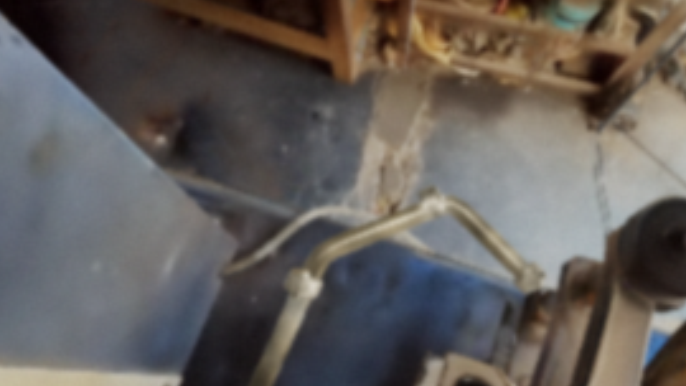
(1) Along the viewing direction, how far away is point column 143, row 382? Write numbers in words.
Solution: Three hundred seven millimetres.
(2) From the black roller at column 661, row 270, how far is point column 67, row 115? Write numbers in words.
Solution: One hundred ninety-three millimetres.
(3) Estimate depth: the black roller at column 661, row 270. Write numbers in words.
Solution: One hundred fifty-one millimetres.
